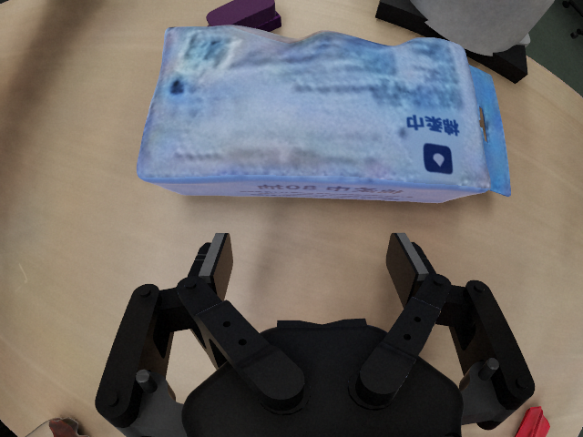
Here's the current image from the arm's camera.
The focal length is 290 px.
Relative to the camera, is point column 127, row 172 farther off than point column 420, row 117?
Yes
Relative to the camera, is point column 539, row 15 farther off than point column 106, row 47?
No
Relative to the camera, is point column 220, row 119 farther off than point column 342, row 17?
No
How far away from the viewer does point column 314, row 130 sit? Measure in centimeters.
15.3
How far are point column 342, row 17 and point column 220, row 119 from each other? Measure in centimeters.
18.5
